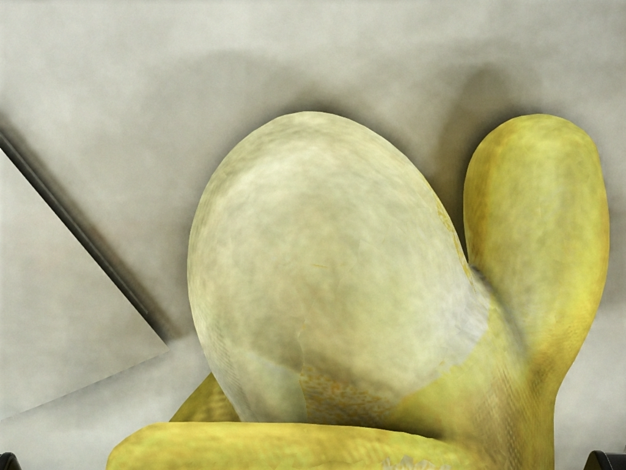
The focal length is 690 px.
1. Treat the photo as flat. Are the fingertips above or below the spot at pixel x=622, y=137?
The fingertips appear below the spot at pixel x=622, y=137 in the photo.
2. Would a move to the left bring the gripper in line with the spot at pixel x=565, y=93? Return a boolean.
false
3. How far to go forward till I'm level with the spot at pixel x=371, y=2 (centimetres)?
Around 3.0 centimetres to go.
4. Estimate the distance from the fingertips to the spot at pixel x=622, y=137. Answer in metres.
0.075 metres in a straight line.
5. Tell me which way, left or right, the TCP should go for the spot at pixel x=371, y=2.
Should be right.
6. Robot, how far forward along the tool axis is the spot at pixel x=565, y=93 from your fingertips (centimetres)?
Around 3.2 centimetres forward.
